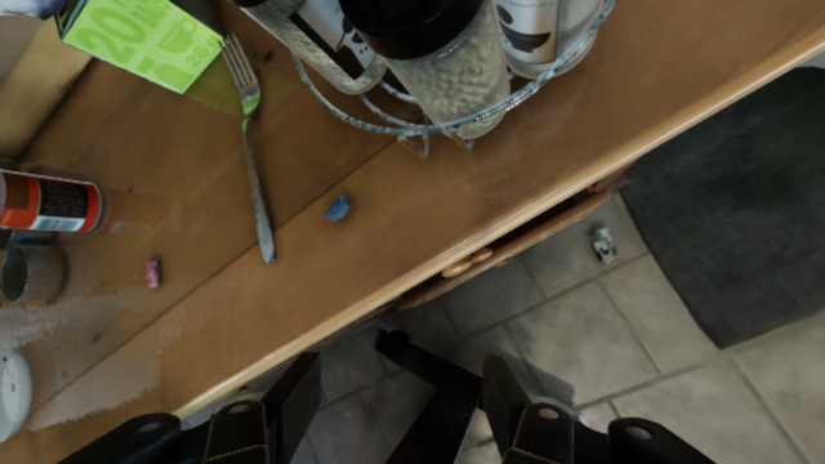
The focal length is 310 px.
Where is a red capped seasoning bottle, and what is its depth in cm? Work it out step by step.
Position in the image: (32, 199)
Opposite edges: (49, 230), (51, 176)
Size in the image = √((51 - 49)² + (230 - 176)²) = 54 px
True size ≈ 5.2 cm
Distance = focal length · true size / size in the image = 310 · 5.2 / 54 = 29.9 cm
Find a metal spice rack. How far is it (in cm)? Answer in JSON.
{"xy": [540, 79], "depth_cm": 12.5}
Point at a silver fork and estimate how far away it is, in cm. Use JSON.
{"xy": [268, 246], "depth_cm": 23.4}
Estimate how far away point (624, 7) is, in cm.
15.9
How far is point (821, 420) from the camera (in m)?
0.739
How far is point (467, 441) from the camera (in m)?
1.039
